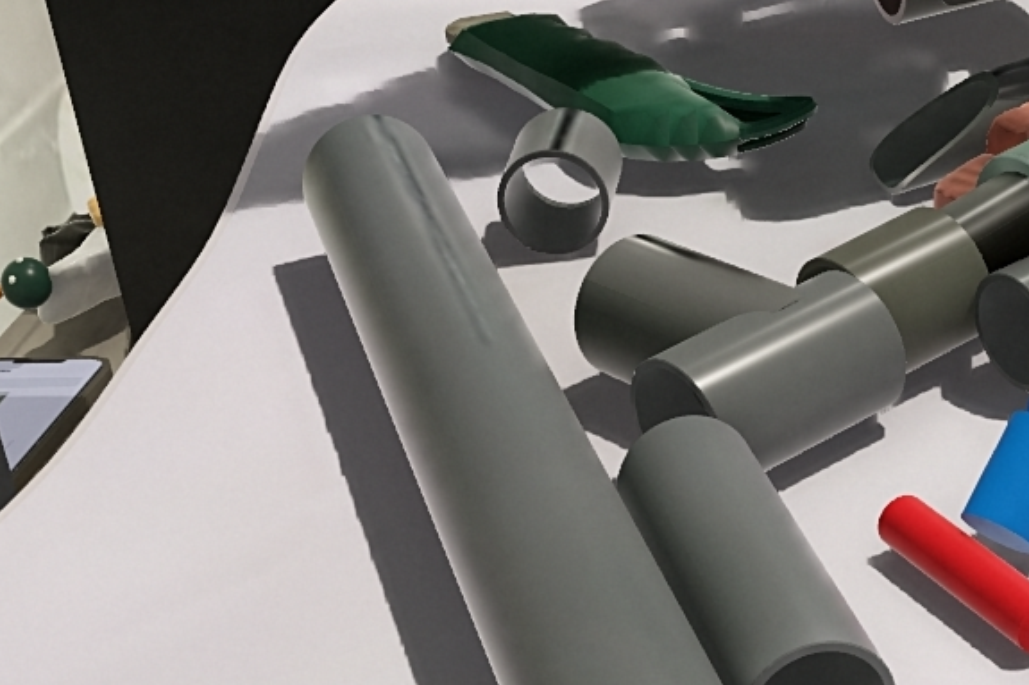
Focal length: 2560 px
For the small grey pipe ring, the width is three centimetres.
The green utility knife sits sixty-eight centimetres from the camera.
